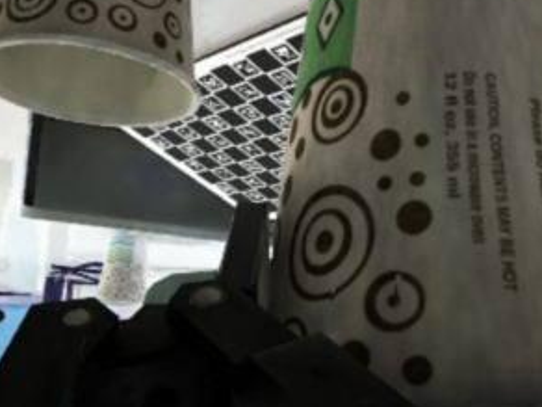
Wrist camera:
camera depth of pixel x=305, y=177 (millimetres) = 148
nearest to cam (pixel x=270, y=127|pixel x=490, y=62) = pixel x=490, y=62
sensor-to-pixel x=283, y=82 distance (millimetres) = 542
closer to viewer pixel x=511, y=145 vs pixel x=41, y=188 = pixel x=511, y=145
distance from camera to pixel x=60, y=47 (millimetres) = 351
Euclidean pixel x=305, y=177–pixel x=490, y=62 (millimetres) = 41
